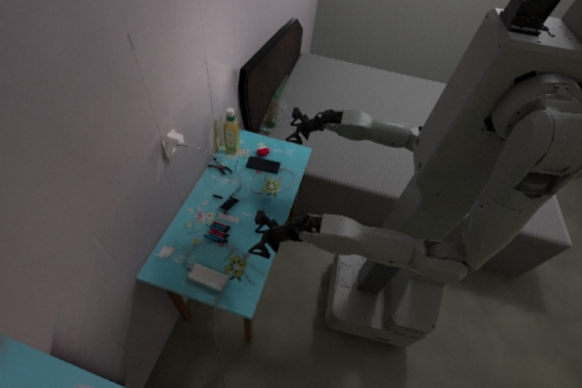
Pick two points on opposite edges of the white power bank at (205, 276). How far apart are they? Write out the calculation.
Real size: about 15.4 cm
Opposite edges: (190, 270), (226, 285)
Apparent size = sqrt((226 - 190)^2 + (285 - 270)^2) = 39 px
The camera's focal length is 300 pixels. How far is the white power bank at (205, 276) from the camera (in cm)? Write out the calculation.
Depth = focal length * real size / apparent size = 300 * 15.4 / 39 = 118.5 cm
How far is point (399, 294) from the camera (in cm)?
150.8
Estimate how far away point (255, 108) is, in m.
1.908
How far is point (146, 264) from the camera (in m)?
1.194
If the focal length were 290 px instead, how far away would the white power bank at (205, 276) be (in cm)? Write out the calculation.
Depth = focal length * real size / apparent size = 290 * 15.4 / 39 = 114.5 cm
